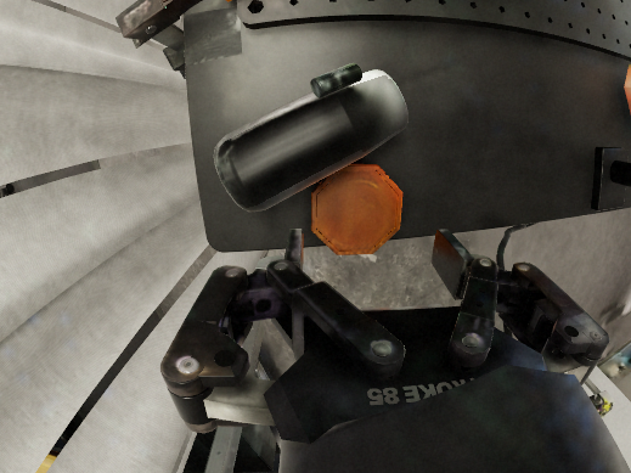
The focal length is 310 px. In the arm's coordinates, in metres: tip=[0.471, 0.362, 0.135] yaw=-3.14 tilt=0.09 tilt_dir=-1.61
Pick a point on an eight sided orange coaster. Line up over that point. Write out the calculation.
Eight sided orange coaster: pixel (364, 221)
Going straight down, the gripper lands at: (358, 218)
Offset right in the picture ≈ 0.004 m
Offset up in the picture ≈ -0.003 m
Picture right, in the arm's axes = (cos(yaw), sin(yaw)) = (cos(-3.14), sin(-3.14)) = (-1.000, -0.002)
Picture up, in the arm's axes = (-sin(yaw), cos(yaw)) = (0.002, -1.000)
Move = offset right × picture right + offset up × picture up = 0.004 × (-1.000, -0.002) + (-0.003) × (0.002, -1.000) = (-0.004, 0.003) m
Target = tip + move = (0.471, 0.362) + (-0.004, 0.003) = (0.467, 0.365) m
Distance to move = √((-0.004)² + 0.003²) = 0.005 m
Lined up already (within 0.02 m)? 0.005 < 0.02, so yes
